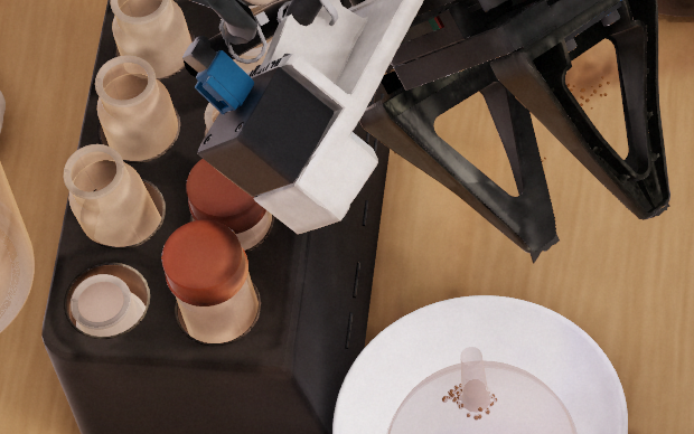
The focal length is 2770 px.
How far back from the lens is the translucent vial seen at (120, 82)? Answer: 109.8 centimetres.
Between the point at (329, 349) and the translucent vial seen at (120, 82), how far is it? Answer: 13.4 centimetres.
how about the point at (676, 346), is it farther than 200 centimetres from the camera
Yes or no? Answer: No.
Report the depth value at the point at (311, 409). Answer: 106.8 centimetres.
